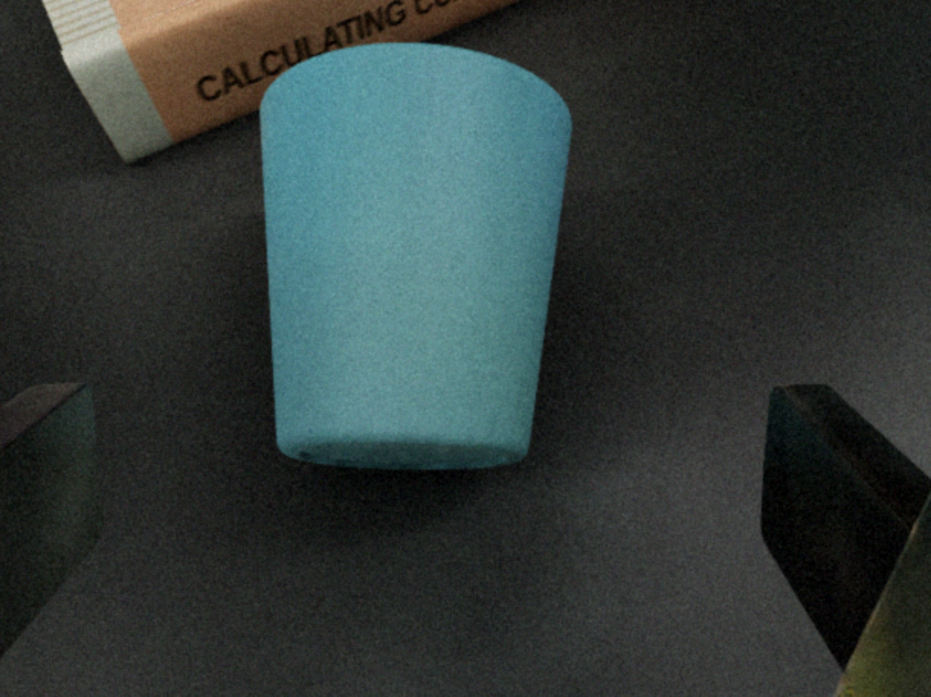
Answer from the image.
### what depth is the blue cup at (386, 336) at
17.0 centimetres

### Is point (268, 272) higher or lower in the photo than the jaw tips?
higher

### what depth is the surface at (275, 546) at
20.9 centimetres

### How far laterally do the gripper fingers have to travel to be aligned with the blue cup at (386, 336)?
left: 1.2 centimetres

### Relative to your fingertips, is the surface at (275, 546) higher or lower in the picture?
lower

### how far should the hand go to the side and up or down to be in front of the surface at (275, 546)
left: 4.3 centimetres, down: 6.5 centimetres

